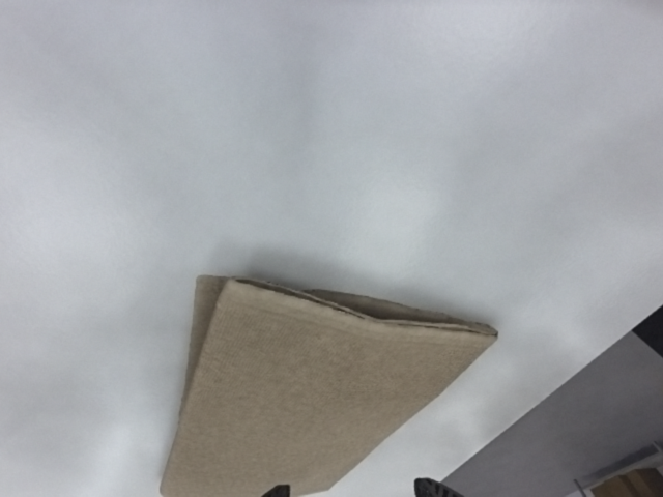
- Tell me the distance between the camera and the brown towel near 329,390. Roughly is fine.
- Roughly 19 centimeters from the viewpoint.
- In the actual world, pixel 591,15 is how far from the brown towel near 329,390? Roughly is fine.
- Best guess: 22 centimeters.
- What depth does the camera see pixel 591,15 at? Roughly is fine.
- 11 centimeters or so.
